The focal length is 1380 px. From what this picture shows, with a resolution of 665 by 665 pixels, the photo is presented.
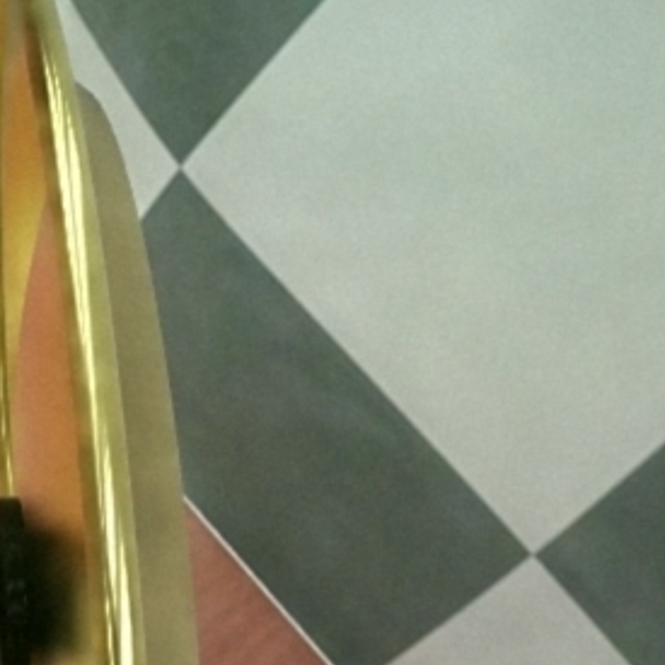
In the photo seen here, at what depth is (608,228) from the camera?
15.20 inches

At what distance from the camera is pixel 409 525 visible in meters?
0.422

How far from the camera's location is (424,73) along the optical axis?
1.327 ft

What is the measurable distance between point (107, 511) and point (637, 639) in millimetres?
321

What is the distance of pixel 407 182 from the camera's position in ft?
1.336

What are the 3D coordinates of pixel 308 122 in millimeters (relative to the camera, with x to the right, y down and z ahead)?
(-7, -62, 418)

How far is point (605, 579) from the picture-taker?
39.9 cm

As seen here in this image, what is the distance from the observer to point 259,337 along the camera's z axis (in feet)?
1.421

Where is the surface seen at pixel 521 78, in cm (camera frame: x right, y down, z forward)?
(5.2, -6.9, 39.3)

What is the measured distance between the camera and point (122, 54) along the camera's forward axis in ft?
1.469

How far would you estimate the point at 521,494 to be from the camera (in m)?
0.405

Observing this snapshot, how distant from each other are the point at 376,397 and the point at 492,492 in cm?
4.5

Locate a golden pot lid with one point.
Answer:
(51, 155)

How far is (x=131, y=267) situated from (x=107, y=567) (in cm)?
3.8
